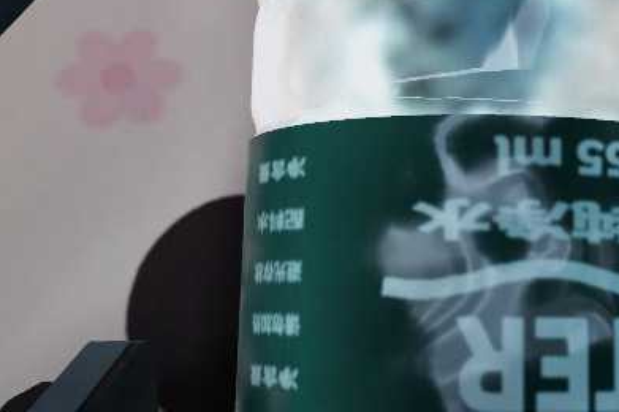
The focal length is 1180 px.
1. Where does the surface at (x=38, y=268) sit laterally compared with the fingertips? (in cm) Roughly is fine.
Left: 7 cm.
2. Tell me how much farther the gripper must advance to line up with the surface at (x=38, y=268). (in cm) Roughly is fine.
3 cm.
